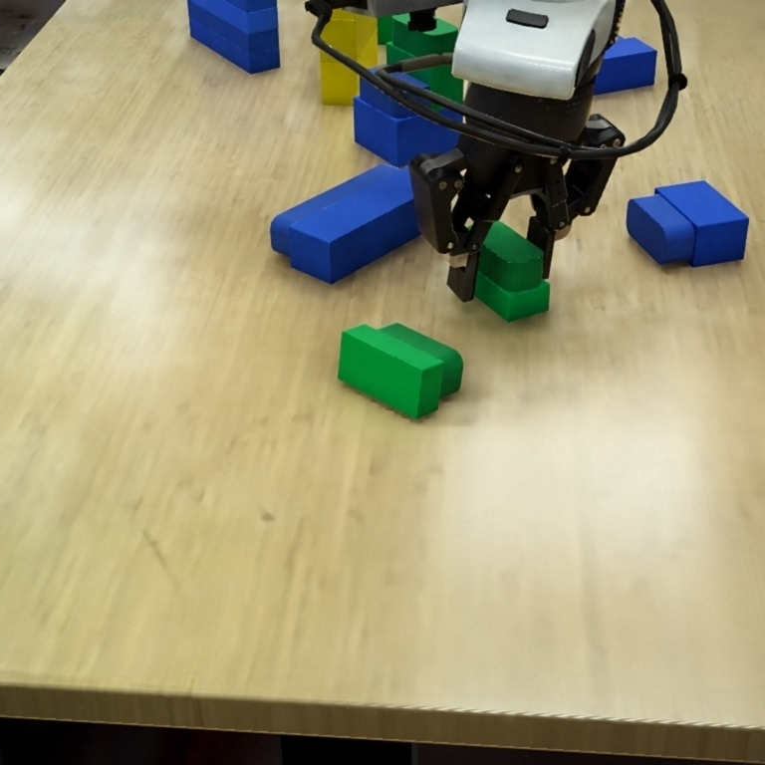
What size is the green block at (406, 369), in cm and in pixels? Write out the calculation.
Real size ≈ 7.2 cm
Edges: (341, 337), (453, 393)
Size in pixels = √((453 − 341)² + (393 − 337)²) = 125 px
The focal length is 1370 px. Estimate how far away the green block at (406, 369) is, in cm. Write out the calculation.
Depth = focal length × real size / size in pixels = 1370 × 7.2 / 125 = 78.9 cm
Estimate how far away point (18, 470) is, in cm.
75.0
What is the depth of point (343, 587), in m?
0.663
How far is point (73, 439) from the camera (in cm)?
77.3
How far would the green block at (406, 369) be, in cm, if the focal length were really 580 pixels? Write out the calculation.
Depth = focal length × real size / size in pixels = 580 × 7.2 / 125 = 33.4 cm
